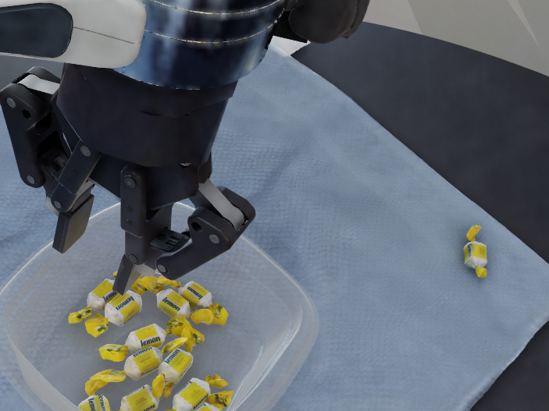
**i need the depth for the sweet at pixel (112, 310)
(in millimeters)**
515

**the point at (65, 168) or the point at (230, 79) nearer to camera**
point at (230, 79)

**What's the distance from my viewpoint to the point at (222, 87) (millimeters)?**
325

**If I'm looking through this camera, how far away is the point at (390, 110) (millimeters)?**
739

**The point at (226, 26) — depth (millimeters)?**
281

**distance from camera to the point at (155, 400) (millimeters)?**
478

